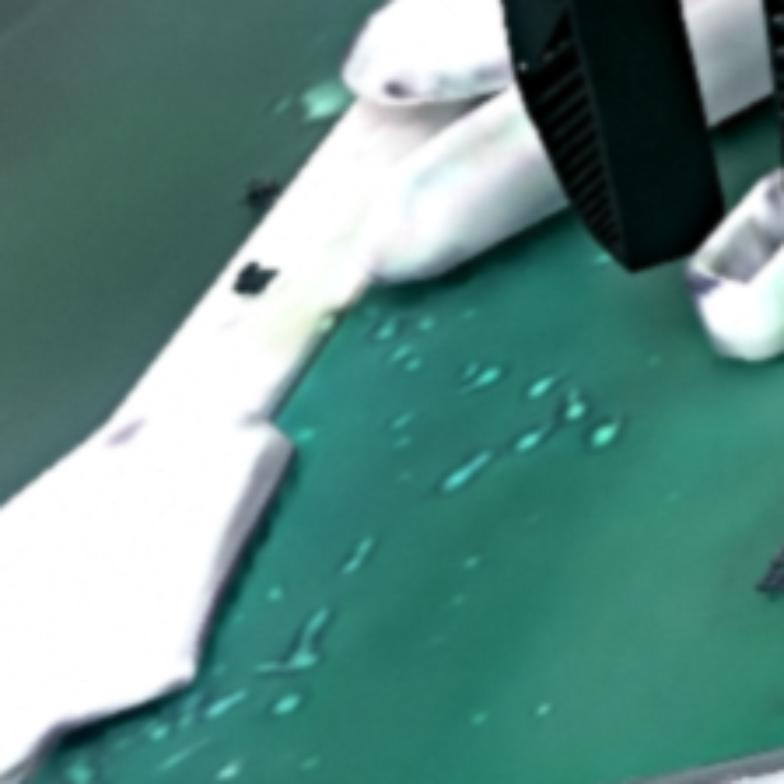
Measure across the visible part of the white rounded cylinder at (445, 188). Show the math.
Physical size ~ 2.8 cm
Opposite edges: (423, 147), (479, 251)
Size in the image = sqrt((479 - 423)**2 + (251 - 147)**2) = 118 px
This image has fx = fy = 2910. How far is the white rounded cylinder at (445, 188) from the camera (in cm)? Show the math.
Distance = focal length * physical size / size in the image = 2910 * 2.8 / 118 = 69.1 cm
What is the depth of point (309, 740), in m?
0.505
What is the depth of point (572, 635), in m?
0.497
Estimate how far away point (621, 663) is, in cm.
48.1
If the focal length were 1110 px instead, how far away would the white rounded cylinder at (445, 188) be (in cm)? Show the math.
Distance = focal length * physical size / size in the image = 1110 * 2.8 / 118 = 26.3 cm
